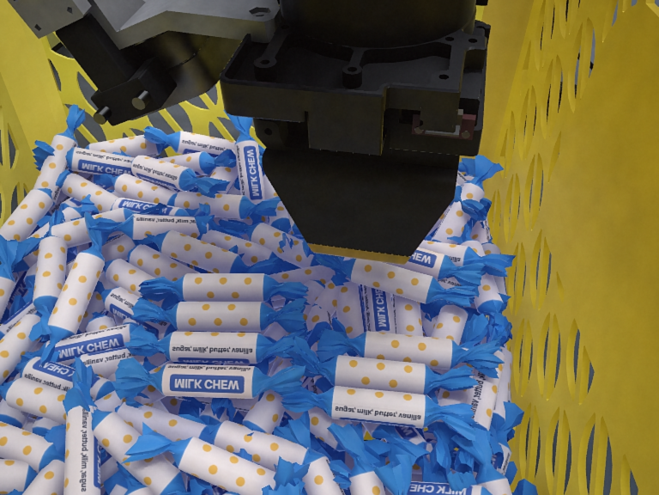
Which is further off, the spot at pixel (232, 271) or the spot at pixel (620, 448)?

The spot at pixel (232, 271)

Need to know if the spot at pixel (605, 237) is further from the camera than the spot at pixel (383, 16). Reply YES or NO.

YES

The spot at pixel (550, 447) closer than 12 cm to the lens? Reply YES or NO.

NO

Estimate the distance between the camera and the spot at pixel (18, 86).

About 32.0 cm

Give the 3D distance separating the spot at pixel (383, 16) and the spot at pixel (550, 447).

About 16.6 cm

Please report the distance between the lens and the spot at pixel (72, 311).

About 25.6 cm

